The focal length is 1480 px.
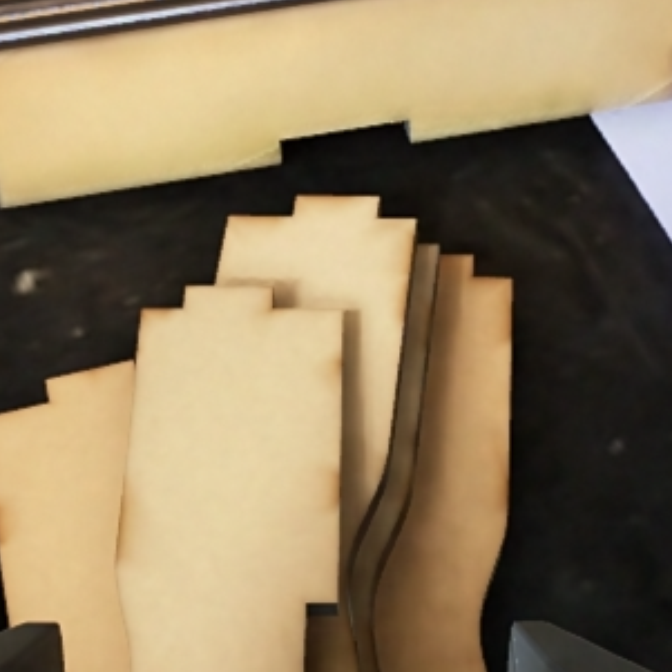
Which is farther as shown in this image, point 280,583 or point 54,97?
point 54,97

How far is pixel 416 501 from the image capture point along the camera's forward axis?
155mm

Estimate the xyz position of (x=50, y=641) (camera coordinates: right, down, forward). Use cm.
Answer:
(-2.0, 2.2, 10.5)

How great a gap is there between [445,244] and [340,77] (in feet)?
0.076

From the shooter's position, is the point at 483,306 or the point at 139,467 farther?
the point at 483,306

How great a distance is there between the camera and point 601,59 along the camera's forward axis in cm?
18.0

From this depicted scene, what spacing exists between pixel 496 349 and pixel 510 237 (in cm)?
1.8

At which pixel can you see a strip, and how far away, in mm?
(411,371), 159 mm

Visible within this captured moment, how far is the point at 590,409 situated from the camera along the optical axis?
165 millimetres

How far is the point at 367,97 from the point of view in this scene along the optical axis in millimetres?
177

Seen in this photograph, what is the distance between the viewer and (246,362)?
0.154 meters

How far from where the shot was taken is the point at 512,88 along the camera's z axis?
18.0 cm

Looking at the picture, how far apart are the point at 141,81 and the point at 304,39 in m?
0.019

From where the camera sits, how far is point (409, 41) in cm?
17.4

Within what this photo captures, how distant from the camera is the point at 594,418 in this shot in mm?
164

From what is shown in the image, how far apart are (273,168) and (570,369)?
0.044m

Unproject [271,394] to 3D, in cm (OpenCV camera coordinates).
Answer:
(-0.7, 0.6, 15.1)
